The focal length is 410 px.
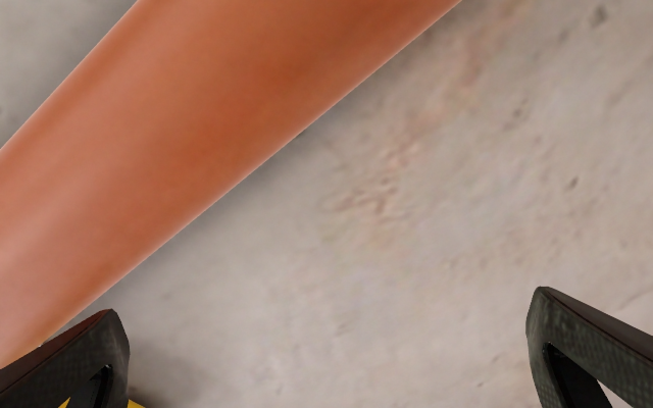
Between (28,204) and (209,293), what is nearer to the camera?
(28,204)

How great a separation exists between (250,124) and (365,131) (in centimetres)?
7.2

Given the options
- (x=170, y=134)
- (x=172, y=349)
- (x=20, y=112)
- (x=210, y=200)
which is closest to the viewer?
(x=170, y=134)

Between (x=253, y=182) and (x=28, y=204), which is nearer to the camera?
(x=28, y=204)

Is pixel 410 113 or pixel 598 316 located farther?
pixel 410 113

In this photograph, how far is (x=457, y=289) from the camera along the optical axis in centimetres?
21.2

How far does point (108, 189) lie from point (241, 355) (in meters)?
0.148

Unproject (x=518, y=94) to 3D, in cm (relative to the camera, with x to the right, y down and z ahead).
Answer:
(7.7, -4.4, 16.3)

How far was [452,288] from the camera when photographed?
21.1cm

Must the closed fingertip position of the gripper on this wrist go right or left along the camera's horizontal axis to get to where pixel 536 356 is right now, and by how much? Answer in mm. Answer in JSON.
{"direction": "right", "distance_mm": 47}

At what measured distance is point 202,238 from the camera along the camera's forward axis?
188mm

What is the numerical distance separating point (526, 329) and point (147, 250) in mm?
114

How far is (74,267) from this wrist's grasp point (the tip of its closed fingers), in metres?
0.082

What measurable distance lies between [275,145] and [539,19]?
0.111 metres

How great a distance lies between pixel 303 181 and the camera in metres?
0.177

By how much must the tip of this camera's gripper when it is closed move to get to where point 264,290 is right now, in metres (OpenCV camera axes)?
(-0.031, 0.016, 0.111)

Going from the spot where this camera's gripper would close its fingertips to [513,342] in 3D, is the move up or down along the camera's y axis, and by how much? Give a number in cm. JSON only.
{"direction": "down", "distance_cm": 5.2}

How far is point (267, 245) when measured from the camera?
192 millimetres

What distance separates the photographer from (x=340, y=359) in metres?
0.233

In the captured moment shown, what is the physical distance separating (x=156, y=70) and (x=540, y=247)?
188 millimetres

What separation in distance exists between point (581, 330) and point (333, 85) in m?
0.078

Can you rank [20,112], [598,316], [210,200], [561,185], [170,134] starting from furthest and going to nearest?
[561,185], [20,112], [210,200], [170,134], [598,316]

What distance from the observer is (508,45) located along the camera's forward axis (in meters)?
0.154

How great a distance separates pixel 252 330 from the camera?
8.60 inches

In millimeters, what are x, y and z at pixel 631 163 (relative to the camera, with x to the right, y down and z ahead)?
(136, -18, 181)

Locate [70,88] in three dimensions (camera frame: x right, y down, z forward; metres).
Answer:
(-0.068, -0.031, 0.108)

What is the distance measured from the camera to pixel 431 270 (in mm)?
205
